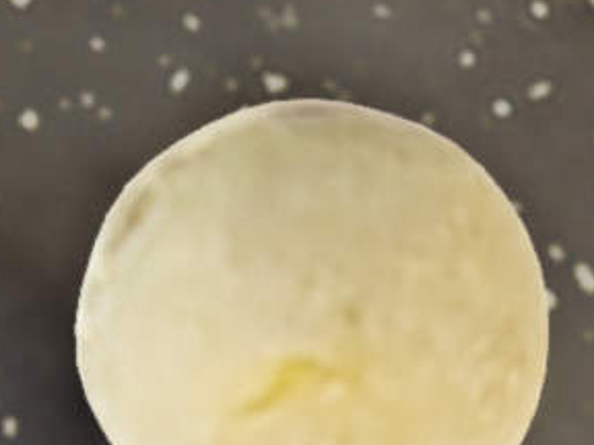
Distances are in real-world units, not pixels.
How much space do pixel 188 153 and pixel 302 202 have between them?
22mm

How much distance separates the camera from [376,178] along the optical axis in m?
0.110

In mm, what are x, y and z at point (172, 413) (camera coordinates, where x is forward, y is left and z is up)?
(108, 17, -26)

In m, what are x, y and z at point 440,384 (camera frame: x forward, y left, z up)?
(0.106, -0.020, -0.022)

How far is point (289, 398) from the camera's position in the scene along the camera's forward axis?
0.104 meters

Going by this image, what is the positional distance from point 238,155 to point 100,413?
0.149 ft

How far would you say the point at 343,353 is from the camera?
0.338 ft

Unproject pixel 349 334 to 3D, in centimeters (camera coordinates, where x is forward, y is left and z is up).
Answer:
(10.3, -0.7, -1.5)

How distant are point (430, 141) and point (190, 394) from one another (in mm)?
53

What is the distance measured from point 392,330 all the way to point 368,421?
0.013m

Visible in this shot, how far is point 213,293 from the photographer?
105 mm

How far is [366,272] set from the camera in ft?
0.340

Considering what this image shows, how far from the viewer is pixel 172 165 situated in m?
0.116

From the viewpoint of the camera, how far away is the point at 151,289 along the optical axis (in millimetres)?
109

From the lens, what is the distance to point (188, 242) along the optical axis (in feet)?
0.352

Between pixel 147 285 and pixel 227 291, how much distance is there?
13mm

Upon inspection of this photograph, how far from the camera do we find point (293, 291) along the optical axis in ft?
0.338
